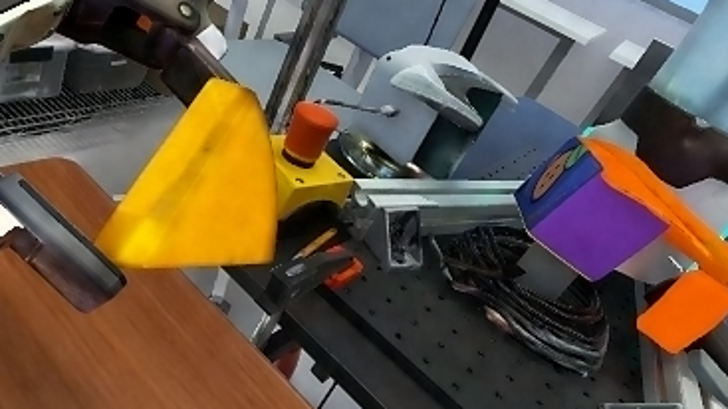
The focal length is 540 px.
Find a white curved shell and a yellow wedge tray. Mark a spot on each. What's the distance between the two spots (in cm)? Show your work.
White curved shell: at (409, 92), depth ≈ 52.1 cm
Yellow wedge tray: at (213, 213), depth ≈ 15.4 cm
Offset across the image ≈ 18.2 cm
Depth offset = 52.1 − 15.4 = 36.7 cm
Total distance = √(offset across the image² + depth offset²) = √(18.2² + 36.7²) = 41.0 cm
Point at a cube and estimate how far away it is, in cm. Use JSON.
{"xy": [611, 229], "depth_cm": 39.8}
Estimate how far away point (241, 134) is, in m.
0.160
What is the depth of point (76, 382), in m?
0.238
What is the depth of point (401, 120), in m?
0.546
